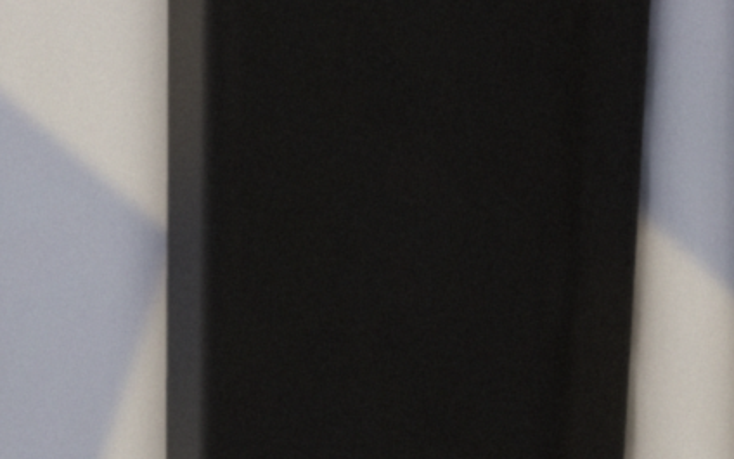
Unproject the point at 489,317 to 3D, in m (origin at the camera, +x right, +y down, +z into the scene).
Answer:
(0.011, 0.008, 0.166)

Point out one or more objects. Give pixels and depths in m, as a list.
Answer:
- black remote [437, 265]: 0.166 m

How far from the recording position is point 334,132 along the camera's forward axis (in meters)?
0.166

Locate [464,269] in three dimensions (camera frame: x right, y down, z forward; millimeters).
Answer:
(9, 4, 166)

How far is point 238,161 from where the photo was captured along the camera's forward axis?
0.168 metres

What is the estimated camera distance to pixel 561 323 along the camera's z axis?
16.6 cm

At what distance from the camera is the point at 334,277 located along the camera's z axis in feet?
0.551

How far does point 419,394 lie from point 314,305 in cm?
1.3

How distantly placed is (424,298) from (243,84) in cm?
2.5

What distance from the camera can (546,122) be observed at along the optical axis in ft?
0.534

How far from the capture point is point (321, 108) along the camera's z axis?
166mm

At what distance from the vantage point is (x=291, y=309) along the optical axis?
0.554 feet

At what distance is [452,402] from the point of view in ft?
0.551
